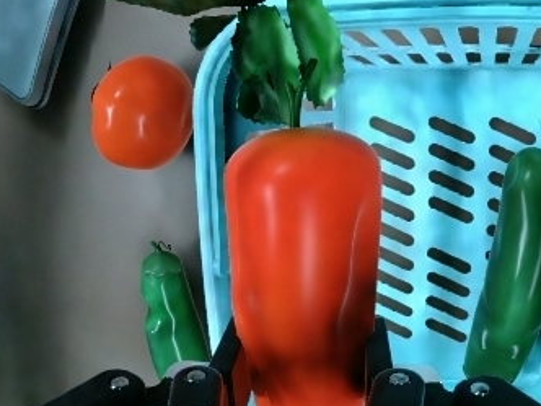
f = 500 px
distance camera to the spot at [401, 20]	17.8 cm
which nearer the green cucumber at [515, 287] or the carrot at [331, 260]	the carrot
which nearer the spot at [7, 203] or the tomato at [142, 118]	the tomato at [142, 118]
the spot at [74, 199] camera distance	47.2 cm
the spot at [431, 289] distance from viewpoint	33.7 cm
